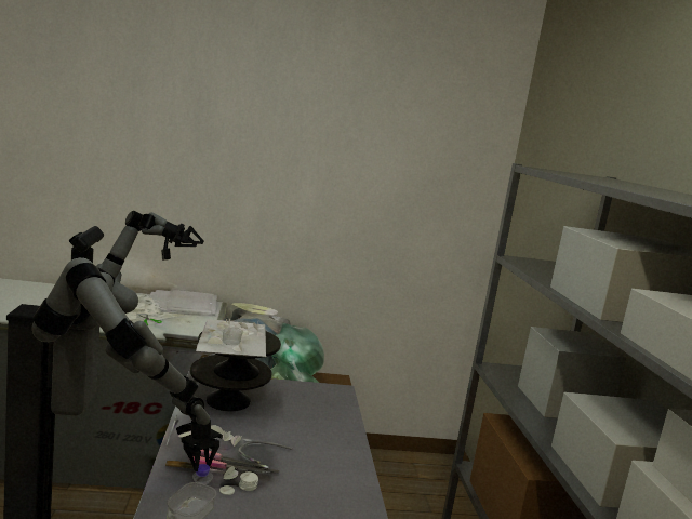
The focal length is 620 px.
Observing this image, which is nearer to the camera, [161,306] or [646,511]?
[646,511]

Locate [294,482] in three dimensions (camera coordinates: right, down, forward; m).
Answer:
(-0.158, 0.686, 1.891)

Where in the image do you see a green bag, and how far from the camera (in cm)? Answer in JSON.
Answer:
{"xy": [307, 357], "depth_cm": 304.4}

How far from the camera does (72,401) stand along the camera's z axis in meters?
1.827

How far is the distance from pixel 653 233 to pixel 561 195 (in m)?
0.736

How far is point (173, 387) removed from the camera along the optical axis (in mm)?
1692

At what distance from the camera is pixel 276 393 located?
247.2 centimetres

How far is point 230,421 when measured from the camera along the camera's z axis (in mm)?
2202

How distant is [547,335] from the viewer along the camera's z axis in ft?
7.105

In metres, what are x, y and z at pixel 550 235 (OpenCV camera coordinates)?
(0.959, -0.114, 2.879)

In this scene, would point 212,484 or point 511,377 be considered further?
point 511,377

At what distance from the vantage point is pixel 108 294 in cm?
159.9

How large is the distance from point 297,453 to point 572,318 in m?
1.301

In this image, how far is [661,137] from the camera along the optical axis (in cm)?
213.2

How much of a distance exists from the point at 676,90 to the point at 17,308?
7.315 ft

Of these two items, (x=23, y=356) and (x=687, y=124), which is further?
(x=687, y=124)

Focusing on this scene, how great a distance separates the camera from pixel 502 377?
93.17 inches

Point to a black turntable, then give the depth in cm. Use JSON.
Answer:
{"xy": [200, 372], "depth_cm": 225.9}

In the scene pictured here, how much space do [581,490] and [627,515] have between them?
18.8 centimetres

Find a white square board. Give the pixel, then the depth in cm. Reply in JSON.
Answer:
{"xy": [249, 343], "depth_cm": 223.8}
